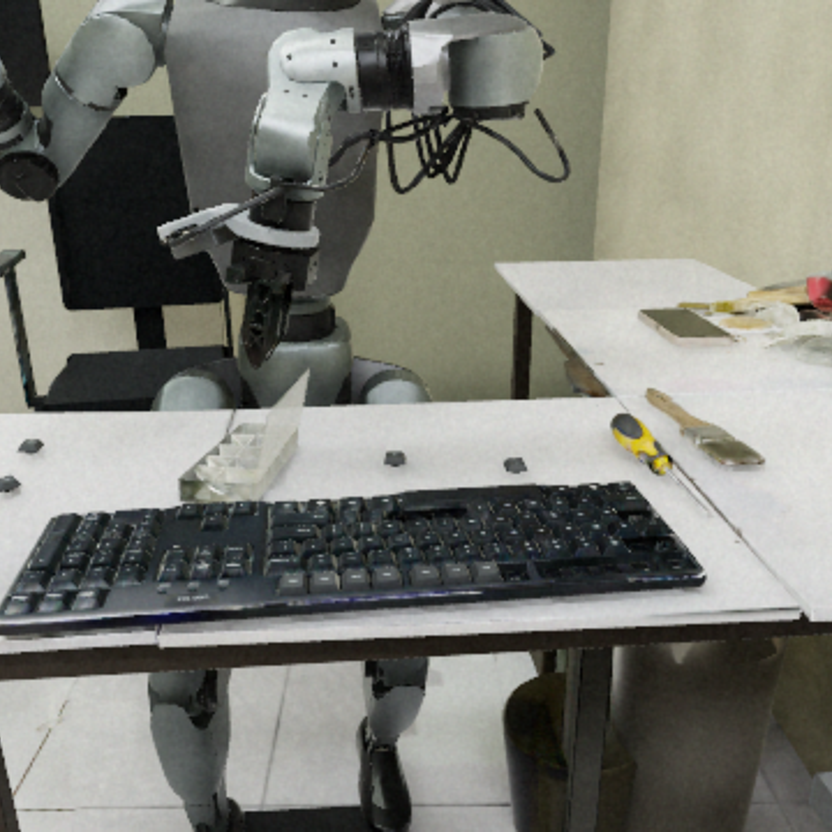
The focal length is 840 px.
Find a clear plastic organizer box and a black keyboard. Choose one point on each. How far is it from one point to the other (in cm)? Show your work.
Clear plastic organizer box: at (225, 470), depth ≈ 67.2 cm
Black keyboard: at (548, 532), depth ≈ 56.7 cm
Gap across the image ≈ 24.4 cm
Depth gap = 67.2 − 56.7 = 10.5 cm
Distance = √(gap across the image² + depth gap²) = √(24.4² + 10.5²) = 26.6 cm
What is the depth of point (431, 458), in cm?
73.6
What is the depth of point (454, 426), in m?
0.808
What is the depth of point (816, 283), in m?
1.060
